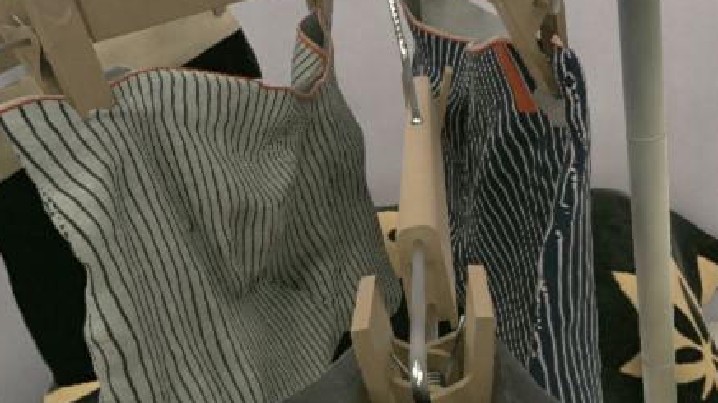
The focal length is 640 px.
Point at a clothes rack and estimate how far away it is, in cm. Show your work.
Location: (643, 2)
Endpoints: (627, 147), (666, 144)
Apparent size = √((666 - 627)² + (147 - 144)²) = 39 px
True size ≈ 2.1 cm
Depth = focal length · true size / apparent size = 640 · 2.1 / 39 = 34.5 cm
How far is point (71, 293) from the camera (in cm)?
30.9
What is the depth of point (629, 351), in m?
0.48
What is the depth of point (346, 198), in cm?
46.5
